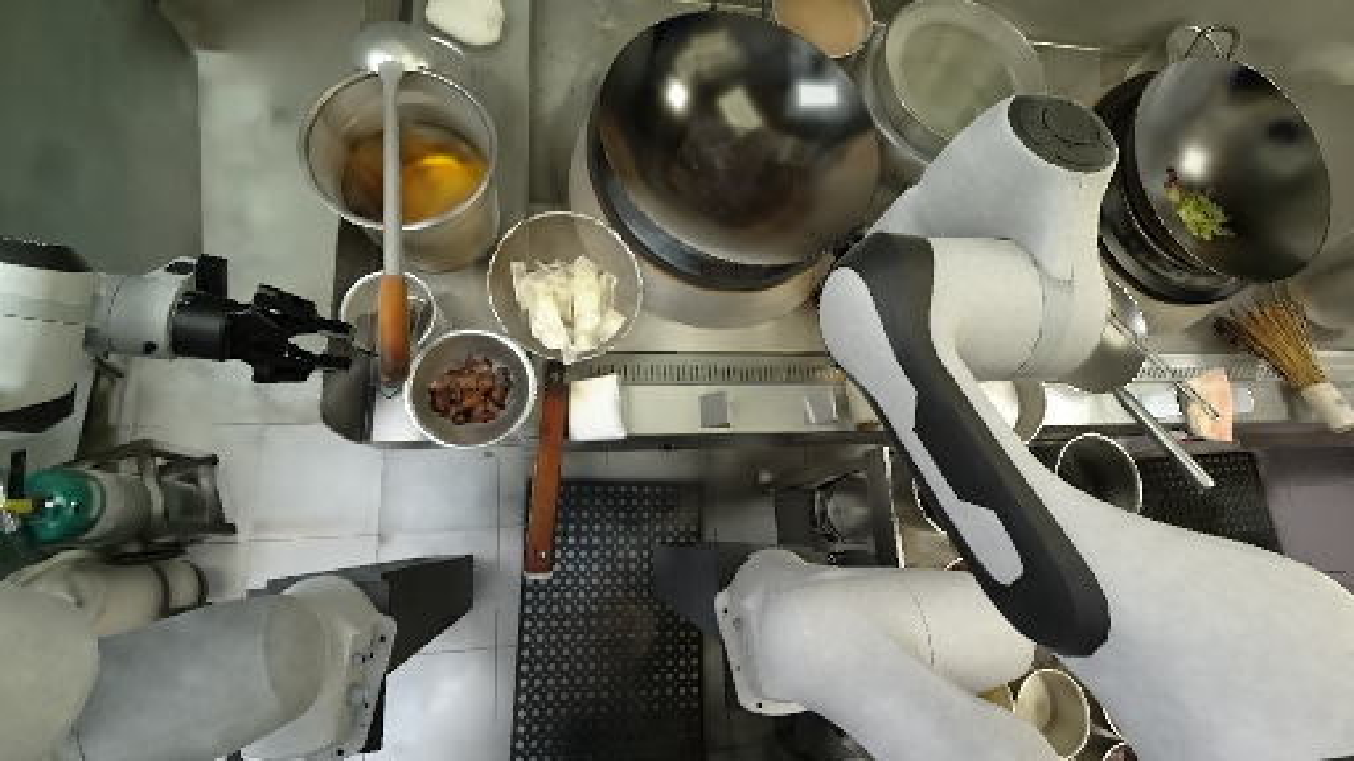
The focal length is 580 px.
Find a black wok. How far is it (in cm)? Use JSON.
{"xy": [707, 122], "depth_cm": 99.8}
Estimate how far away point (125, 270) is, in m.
1.294
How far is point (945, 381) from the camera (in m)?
0.309
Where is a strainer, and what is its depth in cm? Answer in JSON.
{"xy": [614, 257], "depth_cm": 98.2}
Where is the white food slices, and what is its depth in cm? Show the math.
Position in the image: (575, 315)
Opposite edges: (561, 261), (580, 353)
Apparent size = √((580 − 561)² + (353 − 261)²) = 94 px
Real size ≈ 15.8 cm
Depth = focal length × real size ÷ apparent size = 580 × 15.8 ÷ 94 = 97.5 cm
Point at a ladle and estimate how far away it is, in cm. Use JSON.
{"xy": [398, 38], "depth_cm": 77.0}
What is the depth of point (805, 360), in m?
1.073
